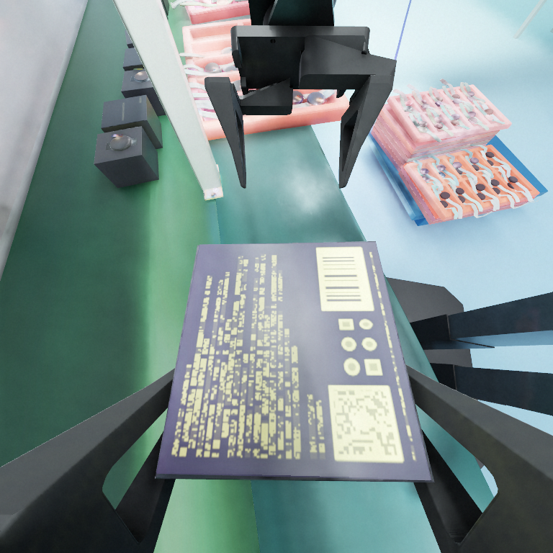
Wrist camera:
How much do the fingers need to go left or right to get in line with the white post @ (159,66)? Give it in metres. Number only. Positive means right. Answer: -0.151
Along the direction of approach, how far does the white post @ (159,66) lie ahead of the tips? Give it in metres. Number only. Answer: 0.226
